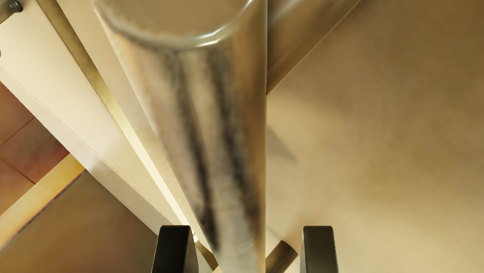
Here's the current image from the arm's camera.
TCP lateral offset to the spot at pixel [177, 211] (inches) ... left: 3.1
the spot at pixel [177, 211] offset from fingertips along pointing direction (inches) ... 7.9
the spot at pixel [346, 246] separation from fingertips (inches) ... 1.3
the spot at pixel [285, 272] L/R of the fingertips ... right
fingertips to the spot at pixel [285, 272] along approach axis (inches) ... 2.7
